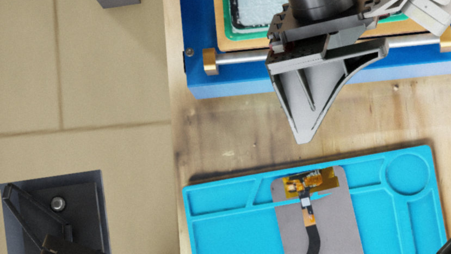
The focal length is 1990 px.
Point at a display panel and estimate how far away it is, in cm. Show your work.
Pixel: (319, 220)
Edge pixels: (278, 225), (353, 208)
Size in the image = sqrt((353 - 278)^2 + (225 - 208)^2) = 77 px
Real size ≈ 7.2 cm
Depth = focal length * real size / size in the image = 1990 * 7.2 / 77 = 186.1 cm
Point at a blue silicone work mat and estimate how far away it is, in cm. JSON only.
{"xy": [232, 219], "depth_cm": 188.3}
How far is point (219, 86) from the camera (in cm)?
183.2
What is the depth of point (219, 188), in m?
1.888
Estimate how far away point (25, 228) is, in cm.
185.1
